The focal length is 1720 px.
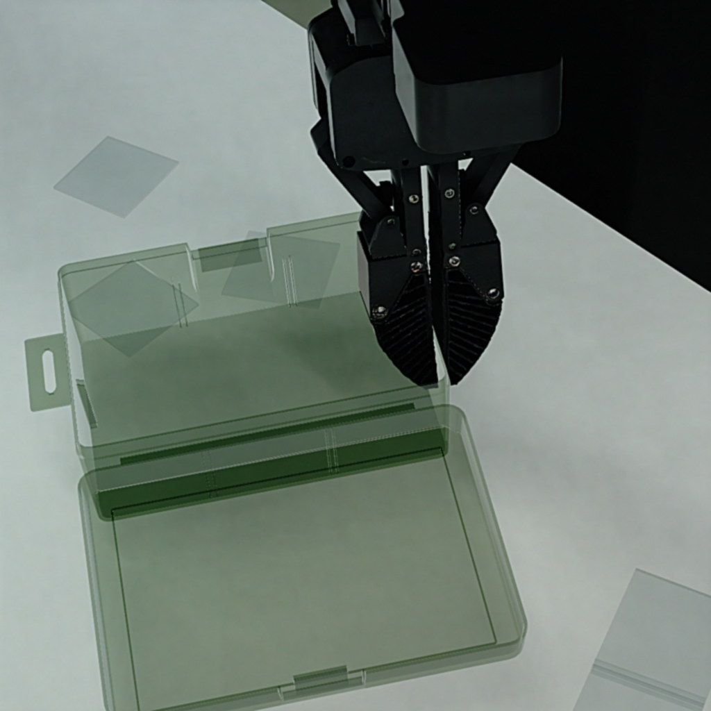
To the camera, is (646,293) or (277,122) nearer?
(646,293)

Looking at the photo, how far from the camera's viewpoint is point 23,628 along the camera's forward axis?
72.9 cm

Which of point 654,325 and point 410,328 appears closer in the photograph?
point 410,328

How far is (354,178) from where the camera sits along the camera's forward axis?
2.264 ft

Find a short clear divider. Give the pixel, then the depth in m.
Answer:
[111,168], 0.930 m

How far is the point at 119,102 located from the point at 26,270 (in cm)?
14.1

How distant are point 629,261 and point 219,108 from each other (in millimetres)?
251

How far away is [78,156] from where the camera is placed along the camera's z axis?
94.2 centimetres

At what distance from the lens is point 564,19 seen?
39.65 inches

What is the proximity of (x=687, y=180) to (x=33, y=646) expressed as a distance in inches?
22.23

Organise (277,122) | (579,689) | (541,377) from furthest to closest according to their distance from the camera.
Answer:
(277,122), (541,377), (579,689)

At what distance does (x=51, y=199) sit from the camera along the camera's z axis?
91.8 cm

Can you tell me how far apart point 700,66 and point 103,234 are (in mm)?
381

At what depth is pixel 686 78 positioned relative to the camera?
1.029m

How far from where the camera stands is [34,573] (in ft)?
2.455

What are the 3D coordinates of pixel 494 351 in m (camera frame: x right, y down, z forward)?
(0.067, -0.002, 0.832)

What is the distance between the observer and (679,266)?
1.162m

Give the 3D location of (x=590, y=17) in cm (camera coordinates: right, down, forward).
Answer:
(13.5, -19.4, 98.9)
